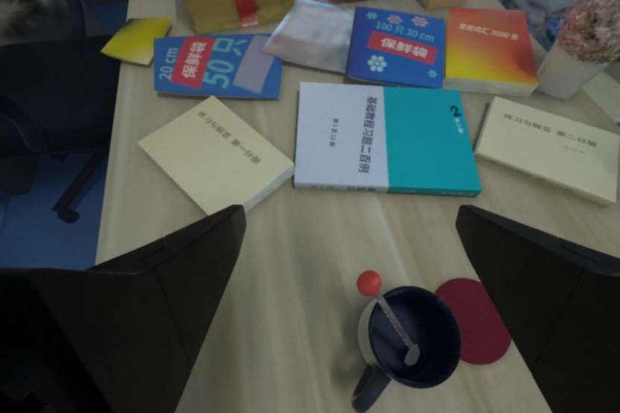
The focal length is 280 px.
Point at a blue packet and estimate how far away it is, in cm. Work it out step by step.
Location: (229, 75)
Opposite edges: (154, 65), (282, 65)
Span in the image = 282 - 154 = 128 px
Physical span: about 22.0 cm
Depth = focal length * physical span / span in the image = 280 * 22.0 / 128 = 48.1 cm
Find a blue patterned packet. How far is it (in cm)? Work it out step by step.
Location: (375, 45)
Opposite edges: (351, 43), (444, 53)
Span in the image = sqrt((444 - 351)^2 + (53 - 43)^2) = 94 px
Physical span: about 16.7 cm
Depth = focal length * physical span / span in the image = 280 * 16.7 / 94 = 49.7 cm
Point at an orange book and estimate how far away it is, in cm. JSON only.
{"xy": [489, 51], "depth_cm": 49.9}
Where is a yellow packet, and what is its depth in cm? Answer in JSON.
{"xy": [139, 49], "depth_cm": 51.9}
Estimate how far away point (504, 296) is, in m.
0.086
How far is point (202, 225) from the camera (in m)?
0.087
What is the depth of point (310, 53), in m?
0.501
